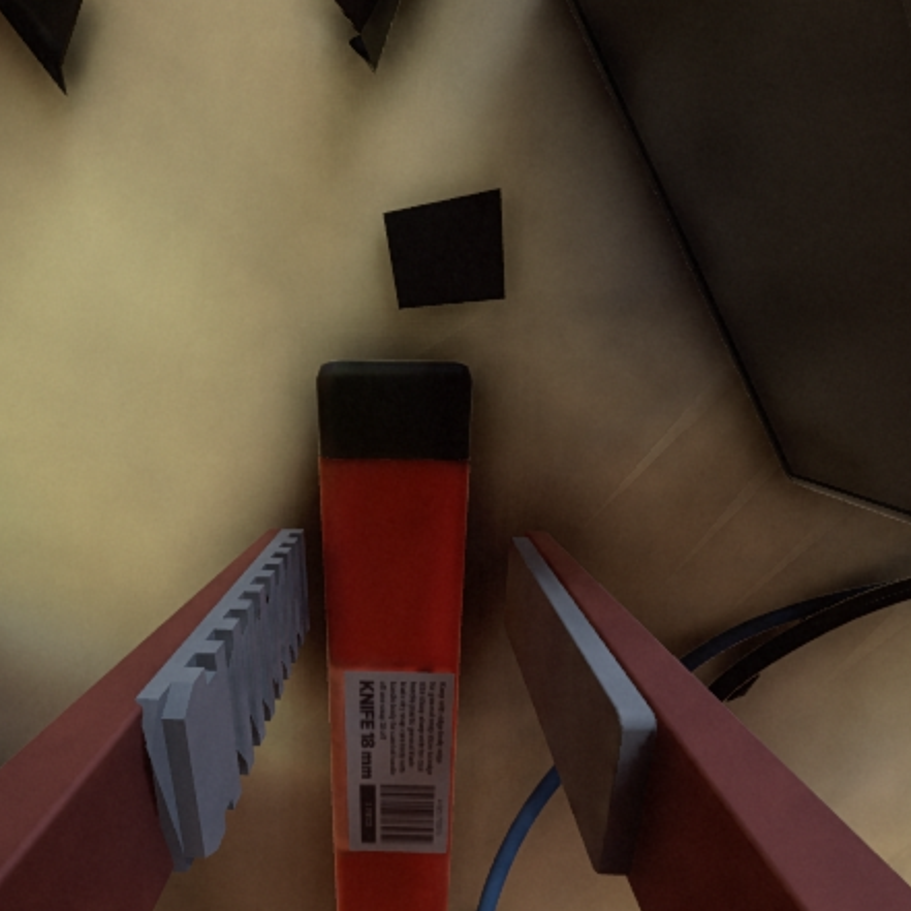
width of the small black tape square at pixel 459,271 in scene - 19 millimeters
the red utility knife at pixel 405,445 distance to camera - 65 millimeters
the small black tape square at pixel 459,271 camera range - 71 millimeters
